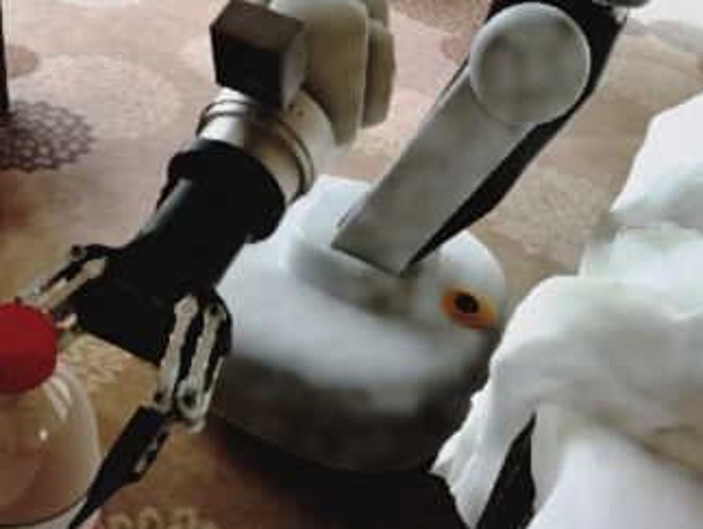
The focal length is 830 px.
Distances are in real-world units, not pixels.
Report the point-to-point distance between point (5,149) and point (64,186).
0.20 m

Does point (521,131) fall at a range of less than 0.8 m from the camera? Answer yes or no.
no

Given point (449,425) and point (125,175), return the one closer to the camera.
point (449,425)

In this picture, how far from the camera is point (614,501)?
0.72 m

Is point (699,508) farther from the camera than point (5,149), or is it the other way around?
point (5,149)

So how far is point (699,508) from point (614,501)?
0.08 m

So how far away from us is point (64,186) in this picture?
1.87 m

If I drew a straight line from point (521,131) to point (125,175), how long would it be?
1.15 m

